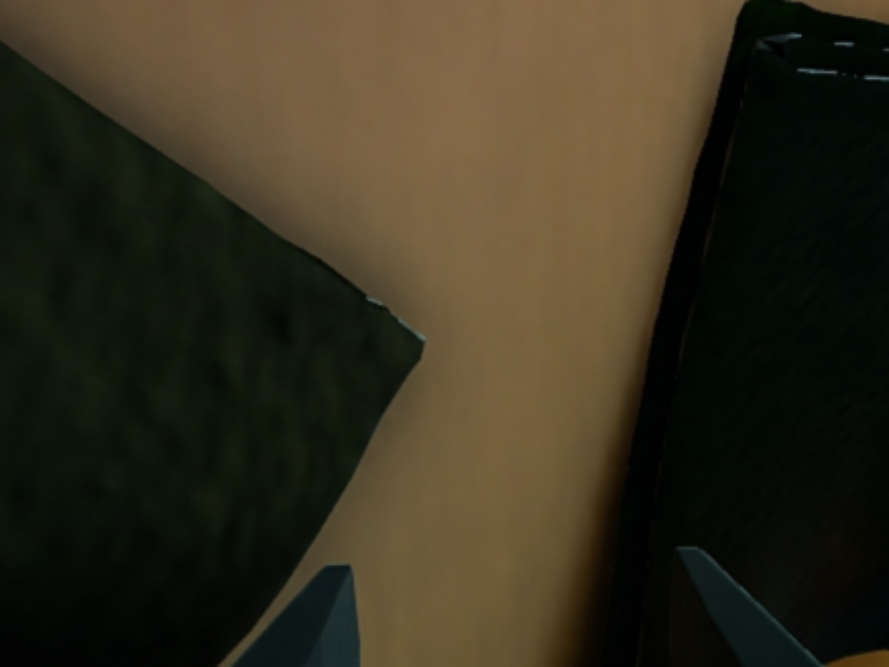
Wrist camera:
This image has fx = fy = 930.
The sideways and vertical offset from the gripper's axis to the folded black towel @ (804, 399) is 5.5 cm right and 1.9 cm down.
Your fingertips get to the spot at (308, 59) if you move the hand 2.4 cm left, 5.4 cm up and 3.3 cm forward.
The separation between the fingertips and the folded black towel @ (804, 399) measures 8.8 cm.
